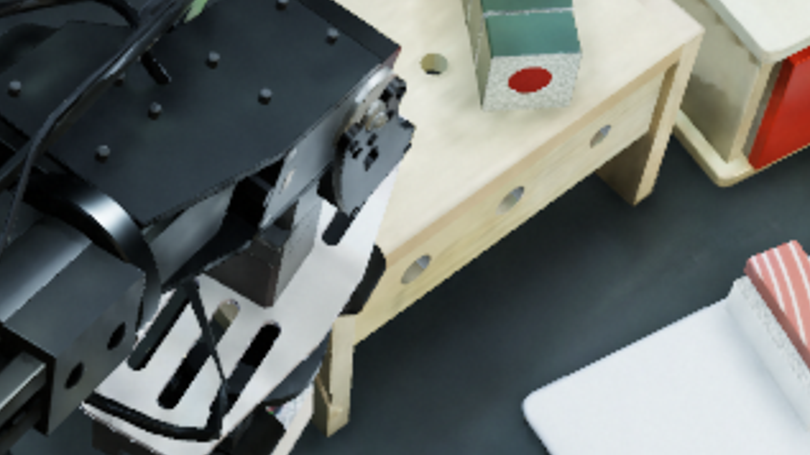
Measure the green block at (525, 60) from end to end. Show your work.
True span ≈ 4.5 cm
Endpoints: (475, 64), (582, 57)
Span in pixels = √((582 − 475)² + (64 − 57)²) = 107 px
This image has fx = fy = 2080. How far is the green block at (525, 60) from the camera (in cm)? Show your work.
Distance = focal length × true span ÷ span in pixels = 2080 × 4.5 ÷ 107 = 87.5 cm
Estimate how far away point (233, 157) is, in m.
0.515
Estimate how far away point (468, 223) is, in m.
0.865
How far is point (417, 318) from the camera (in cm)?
94.7
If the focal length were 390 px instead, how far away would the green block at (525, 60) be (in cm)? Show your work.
Distance = focal length × true span ÷ span in pixels = 390 × 4.5 ÷ 107 = 16.4 cm
